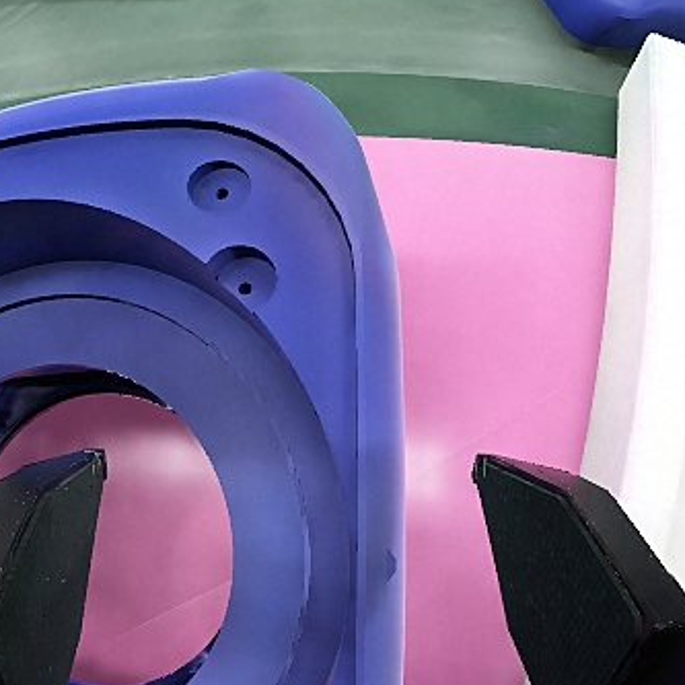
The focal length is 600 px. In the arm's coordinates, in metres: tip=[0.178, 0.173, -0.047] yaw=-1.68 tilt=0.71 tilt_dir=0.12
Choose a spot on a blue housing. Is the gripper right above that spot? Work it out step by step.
Blue housing: at (605, 7)
Where the gripper would land: (306, 475)
Gap right in the picture ≈ 0.142 m
Gap up in the picture ≈ 0.217 m
Picture right, in the arm's axes = (cos(yaw), sin(yaw)) = (cos(-1.68), sin(-1.68)) = (-0.109, -0.994)
Picture up, in the arm's axes = (-sin(yaw), cos(yaw)) = (0.994, -0.109)
Move = gap right × picture right + gap up × picture up = 0.142 × (-0.109, -0.994) + 0.217 × (0.994, -0.109) = (0.200, -0.165) m
Target = tip + move = (0.178, 0.173) + (0.200, -0.165) = (0.378, 0.008) m
Length of the move = √(0.200² + (-0.165)²) = 0.259 m
Lined up (within 0.02 m)? 0.259 ≥ 0.02, so no
